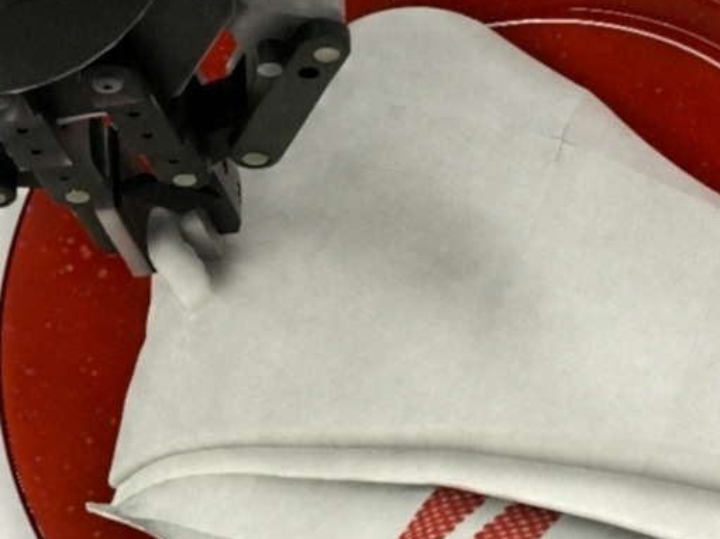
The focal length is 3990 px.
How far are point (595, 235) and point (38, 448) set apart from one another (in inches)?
5.85

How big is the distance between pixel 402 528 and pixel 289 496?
28 mm

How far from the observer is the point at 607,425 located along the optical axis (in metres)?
0.916

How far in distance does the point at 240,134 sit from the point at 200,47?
0.037m

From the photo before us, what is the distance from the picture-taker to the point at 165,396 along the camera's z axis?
93.3cm

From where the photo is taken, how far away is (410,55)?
0.991 metres

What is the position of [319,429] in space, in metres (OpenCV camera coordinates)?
(-0.009, 0.037, 0.919)

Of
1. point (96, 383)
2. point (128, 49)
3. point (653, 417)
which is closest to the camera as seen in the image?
point (128, 49)

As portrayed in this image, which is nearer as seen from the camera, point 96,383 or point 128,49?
point 128,49

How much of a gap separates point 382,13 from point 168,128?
14.5 centimetres

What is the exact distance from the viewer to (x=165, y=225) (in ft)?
3.060

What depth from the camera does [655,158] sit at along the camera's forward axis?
3.171 feet

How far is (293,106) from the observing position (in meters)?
0.876

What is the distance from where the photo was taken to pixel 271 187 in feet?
3.154

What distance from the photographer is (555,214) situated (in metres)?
0.949

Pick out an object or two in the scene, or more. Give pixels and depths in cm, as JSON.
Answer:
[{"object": "white cloth", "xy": [581, 380], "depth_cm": 92.5}]

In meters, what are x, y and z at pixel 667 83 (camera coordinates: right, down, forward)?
(0.077, -0.047, 1.006)
